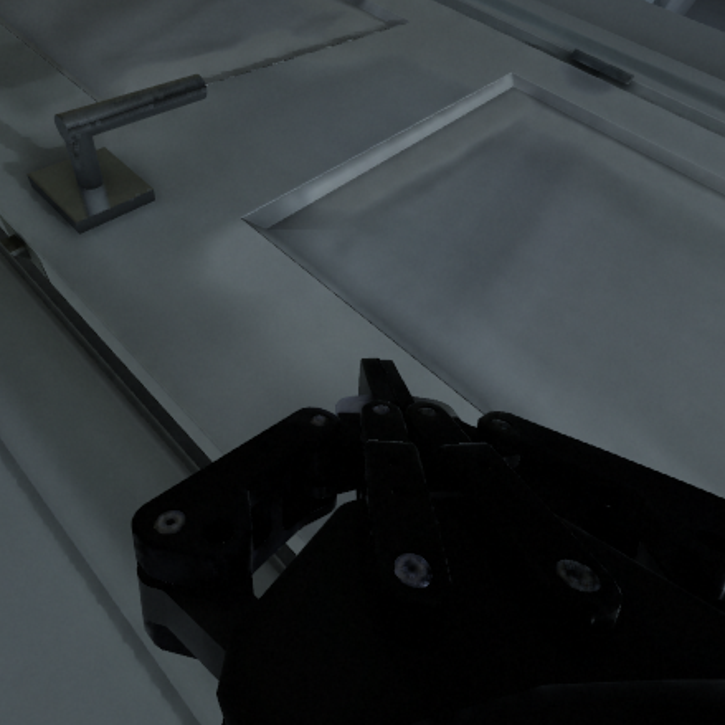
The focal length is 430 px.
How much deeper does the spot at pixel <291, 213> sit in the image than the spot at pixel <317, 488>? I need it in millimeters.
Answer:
229
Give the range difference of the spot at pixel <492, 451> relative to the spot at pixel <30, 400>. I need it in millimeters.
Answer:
-197
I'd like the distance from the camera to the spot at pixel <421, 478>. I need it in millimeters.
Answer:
93
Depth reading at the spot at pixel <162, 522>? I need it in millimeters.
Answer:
79
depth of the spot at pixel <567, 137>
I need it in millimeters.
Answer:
534
